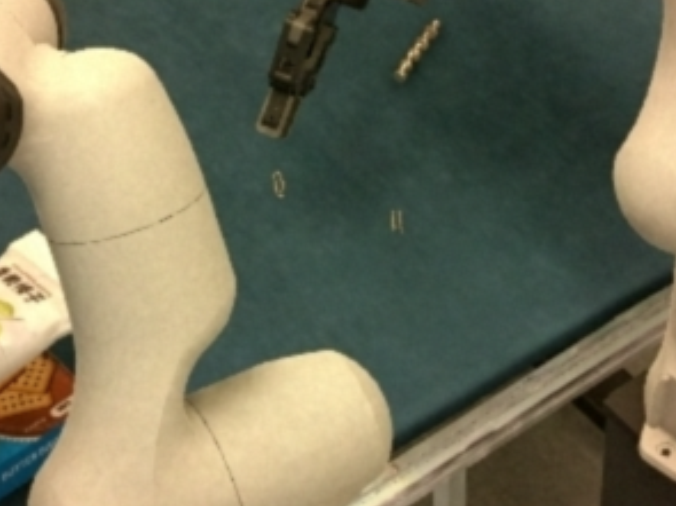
Has the spot at (475, 291) got more than 2m of space between it and the camera?
a: Yes b: No
Answer: a
Depth estimate for the spot at (512, 42), please.
a: 1.55m b: 2.68m c: 8.05m d: 4.65m
Answer: b
How far back from the lens is the spot at (638, 214)?
a: 3.25m b: 5.03m c: 2.10m d: 1.35m
Answer: c
How far back from the lens is the spot at (654, 138)?
a: 4.45m b: 1.42m c: 3.04m d: 2.08m
Answer: d
How much farther than the spot at (124, 495) is the spot at (484, 46) from the camera?
a: 0.36m b: 0.25m c: 0.79m d: 0.54m
Answer: c
I'd like the distance from the camera to the spot at (161, 218).
a: 1.86m b: 0.92m
Answer: a
What's the 3D distance the spot at (161, 218) to the spot at (475, 291)?
a: 2.05m b: 1.42m c: 0.98m d: 0.68m
Answer: d
